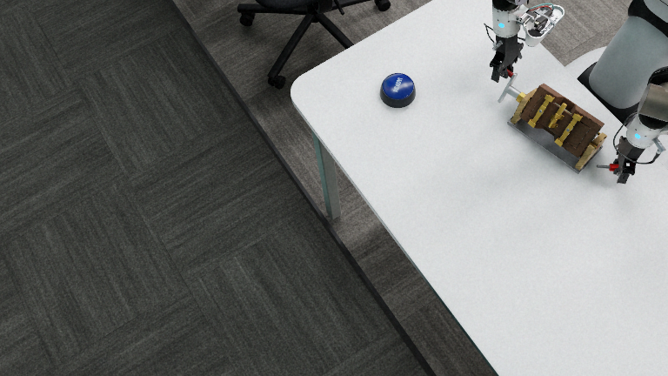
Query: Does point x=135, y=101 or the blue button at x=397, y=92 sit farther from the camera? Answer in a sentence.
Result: Out of point x=135, y=101 and the blue button at x=397, y=92, the one further from the camera is point x=135, y=101.
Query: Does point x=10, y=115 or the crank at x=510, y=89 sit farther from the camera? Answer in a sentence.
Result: Out of point x=10, y=115 and the crank at x=510, y=89, the one further from the camera is point x=10, y=115.
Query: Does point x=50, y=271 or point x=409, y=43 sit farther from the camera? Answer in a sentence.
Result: Out of point x=50, y=271 and point x=409, y=43, the one further from the camera is point x=50, y=271.
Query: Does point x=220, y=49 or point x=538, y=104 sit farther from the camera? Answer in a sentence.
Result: Out of point x=220, y=49 and point x=538, y=104, the one further from the camera is point x=220, y=49.
